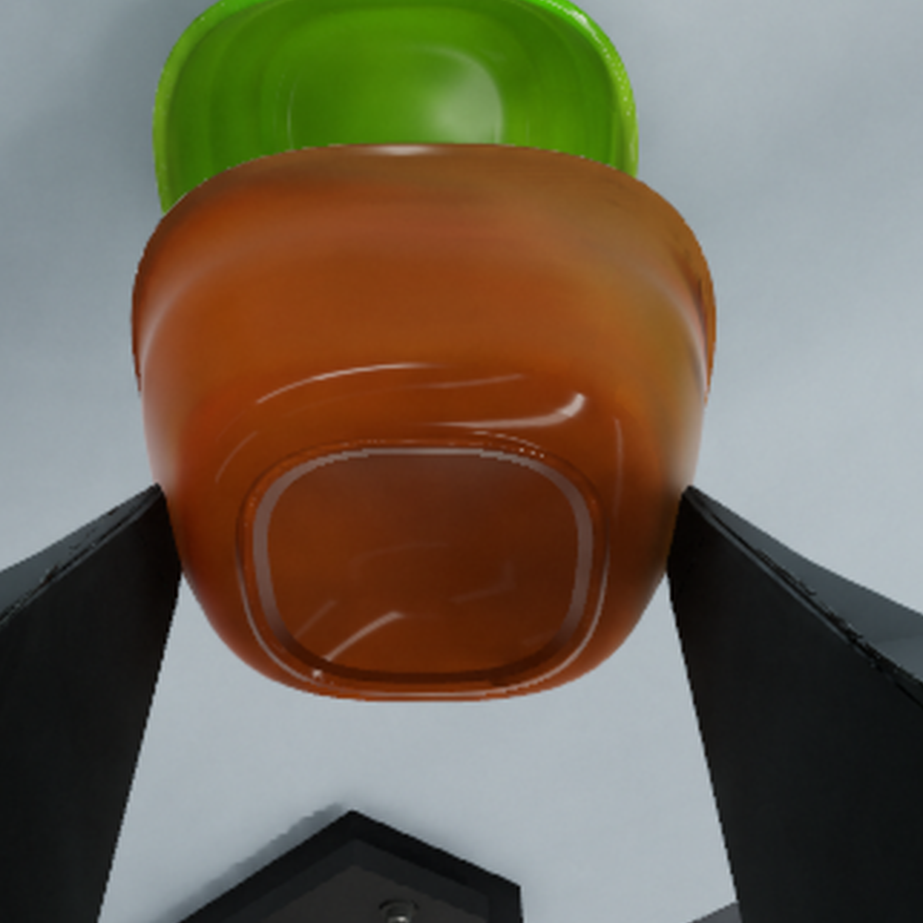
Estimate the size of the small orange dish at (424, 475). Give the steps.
Physical size ~ 7.9 cm
Edges: (141, 422), (704, 422)
Size in pixels = 704 - 141 = 563 px
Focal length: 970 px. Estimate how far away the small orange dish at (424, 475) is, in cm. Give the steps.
Depth = focal length * physical size / size in pixels = 970 * 7.9 / 563 = 13.6 cm
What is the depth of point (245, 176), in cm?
14.0
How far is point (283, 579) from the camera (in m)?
0.137
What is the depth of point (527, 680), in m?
0.148
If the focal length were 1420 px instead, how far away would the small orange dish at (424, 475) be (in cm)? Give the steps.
Depth = focal length * physical size / size in pixels = 1420 * 7.9 / 563 = 19.9 cm
